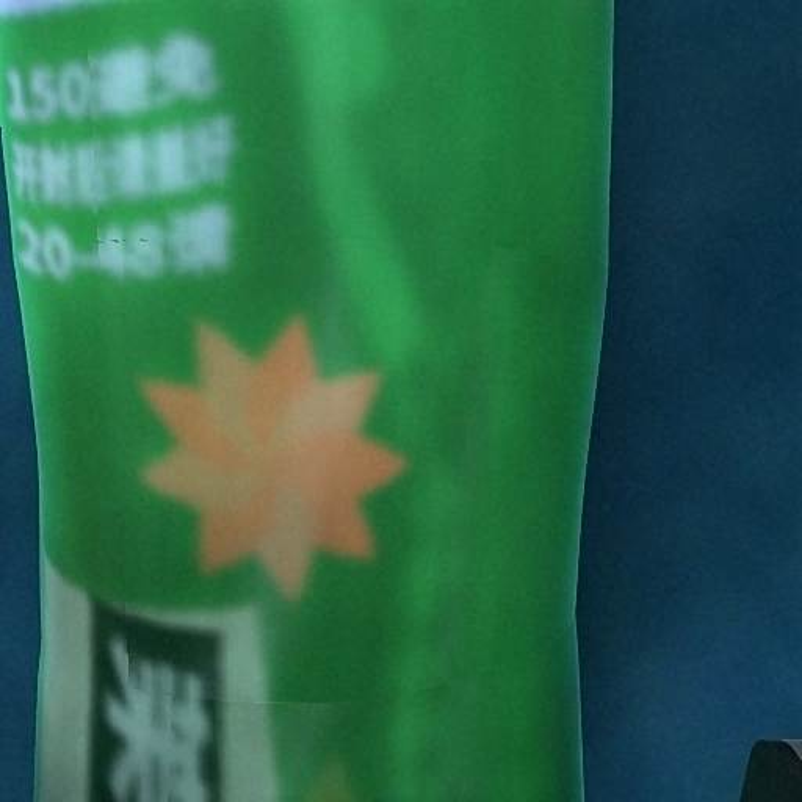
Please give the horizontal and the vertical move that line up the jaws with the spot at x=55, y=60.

It needs 21 mm left and 70 mm up.

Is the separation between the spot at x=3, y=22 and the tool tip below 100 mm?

yes

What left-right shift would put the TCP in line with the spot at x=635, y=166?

44 mm right, more or less.

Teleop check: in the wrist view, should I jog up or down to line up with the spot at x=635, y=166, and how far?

Jog 57 mm up.

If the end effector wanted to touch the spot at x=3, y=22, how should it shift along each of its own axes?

You'd move 28 mm left, 73 mm up and 14 mm forward.

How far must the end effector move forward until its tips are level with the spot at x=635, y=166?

Roughly 60 mm ahead of the tips.

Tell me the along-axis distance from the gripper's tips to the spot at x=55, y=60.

7 mm or so.

